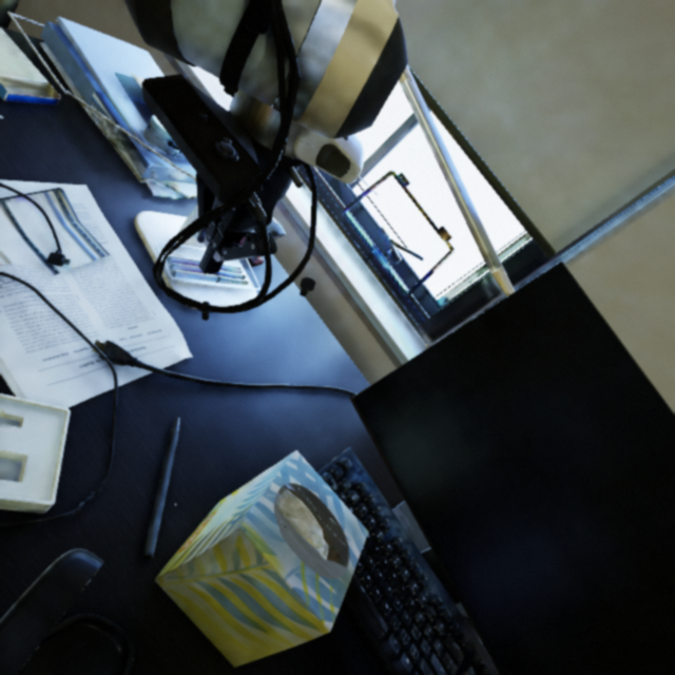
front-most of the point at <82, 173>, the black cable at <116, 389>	the black cable at <116, 389>
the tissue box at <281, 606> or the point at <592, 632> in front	the tissue box at <281, 606>
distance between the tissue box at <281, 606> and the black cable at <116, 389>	27.4 centimetres
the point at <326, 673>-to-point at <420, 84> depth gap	42.3 centimetres
